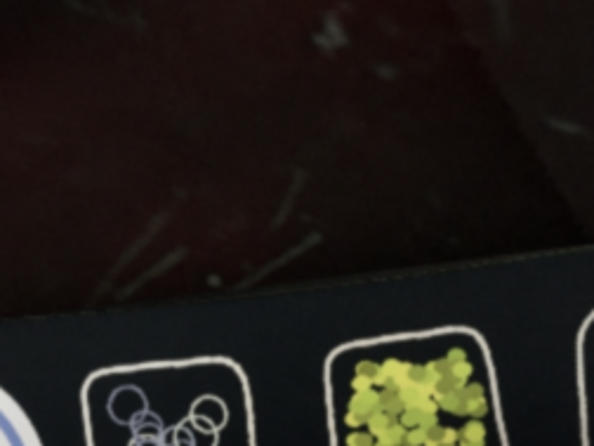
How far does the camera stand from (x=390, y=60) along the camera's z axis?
0.451 feet

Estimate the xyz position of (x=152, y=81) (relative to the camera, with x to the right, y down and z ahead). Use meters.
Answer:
(-0.027, -0.026, 0.135)

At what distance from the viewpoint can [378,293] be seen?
0.339 feet

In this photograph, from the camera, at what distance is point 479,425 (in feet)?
0.333

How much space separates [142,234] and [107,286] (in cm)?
1.1

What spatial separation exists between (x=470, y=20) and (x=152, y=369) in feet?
0.284

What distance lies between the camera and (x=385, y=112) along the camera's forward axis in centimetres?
13.6

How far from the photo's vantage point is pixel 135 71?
0.443ft

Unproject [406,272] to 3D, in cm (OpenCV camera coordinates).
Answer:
(1.6, 0.7, 10.5)

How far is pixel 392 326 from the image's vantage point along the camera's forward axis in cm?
10.3

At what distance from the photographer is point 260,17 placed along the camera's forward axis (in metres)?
0.138

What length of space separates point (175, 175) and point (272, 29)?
0.106 feet

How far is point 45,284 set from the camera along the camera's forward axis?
0.129 metres

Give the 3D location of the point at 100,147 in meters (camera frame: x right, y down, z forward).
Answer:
(-0.036, -0.014, 0.133)

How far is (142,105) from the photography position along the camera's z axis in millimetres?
134
